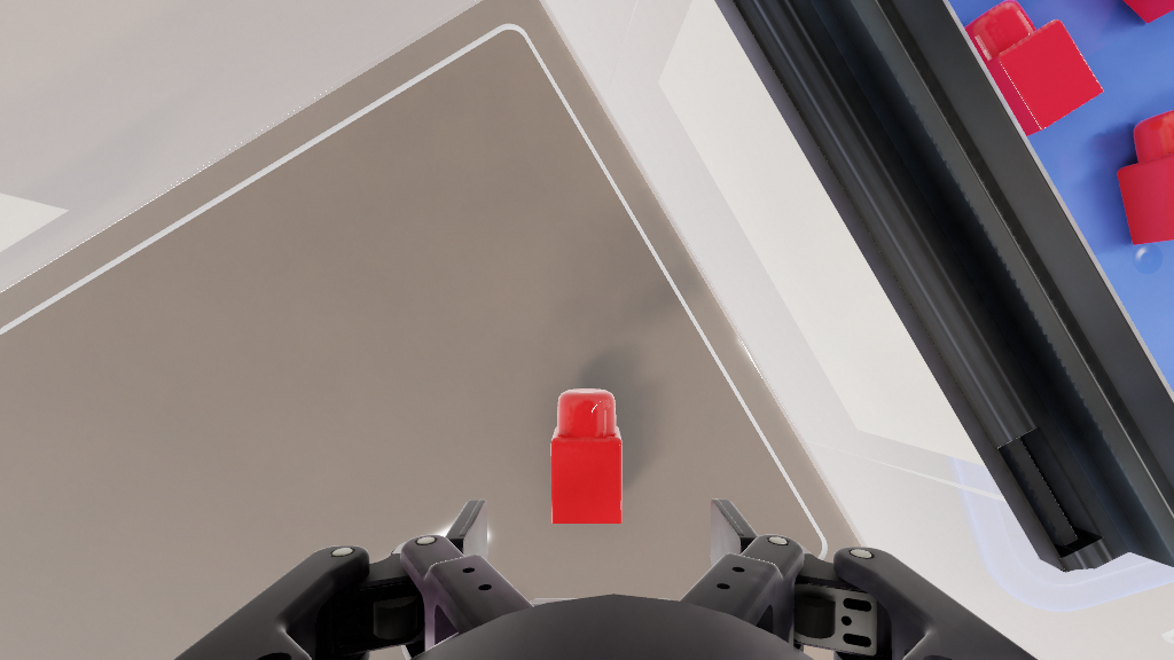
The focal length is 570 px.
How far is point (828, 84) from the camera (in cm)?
11.7
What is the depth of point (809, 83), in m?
0.117
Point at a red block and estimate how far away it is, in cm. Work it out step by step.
Location: (592, 432)
Edges: (586, 388), (586, 523)
Apparent span = 523 - 388 = 135 px
Real span ≈ 5.9 cm
Depth = focal length · real span / apparent span = 570 · 5.9 / 135 = 24.9 cm
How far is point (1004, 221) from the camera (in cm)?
10.8
